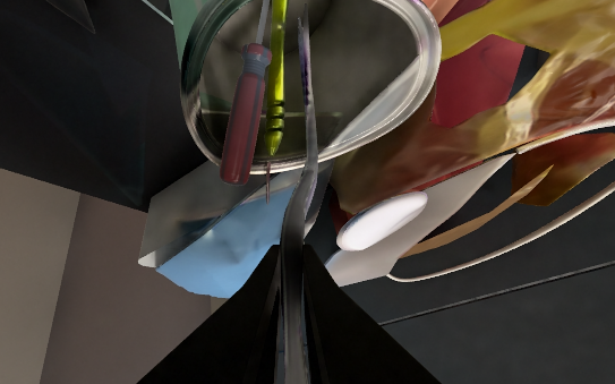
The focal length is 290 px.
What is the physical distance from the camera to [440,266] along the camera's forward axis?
361 millimetres

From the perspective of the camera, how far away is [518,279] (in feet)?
1.06

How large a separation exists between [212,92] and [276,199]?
9.9cm

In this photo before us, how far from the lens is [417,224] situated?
7.82 inches

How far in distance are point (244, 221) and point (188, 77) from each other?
15.7 centimetres

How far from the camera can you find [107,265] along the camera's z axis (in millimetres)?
763

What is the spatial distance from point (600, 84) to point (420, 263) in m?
0.27

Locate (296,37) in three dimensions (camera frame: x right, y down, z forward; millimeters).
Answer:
(-8, -101, 190)

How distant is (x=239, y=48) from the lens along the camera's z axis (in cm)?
18.6

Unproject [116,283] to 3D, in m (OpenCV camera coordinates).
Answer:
(-0.481, 0.229, 0.713)

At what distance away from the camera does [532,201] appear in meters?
0.28

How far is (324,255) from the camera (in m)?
0.44

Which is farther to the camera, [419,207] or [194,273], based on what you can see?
[194,273]

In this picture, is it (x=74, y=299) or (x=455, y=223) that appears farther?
(x=74, y=299)

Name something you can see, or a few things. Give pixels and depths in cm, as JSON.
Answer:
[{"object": "tweezers", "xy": [297, 223], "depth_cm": 11.6}, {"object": "red handled screwdriver", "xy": [238, 159], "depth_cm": 12.5}]

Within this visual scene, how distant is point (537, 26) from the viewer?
132 mm

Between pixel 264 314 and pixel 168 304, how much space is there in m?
0.62

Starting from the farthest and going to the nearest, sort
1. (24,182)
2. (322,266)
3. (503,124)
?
1. (24,182)
2. (503,124)
3. (322,266)
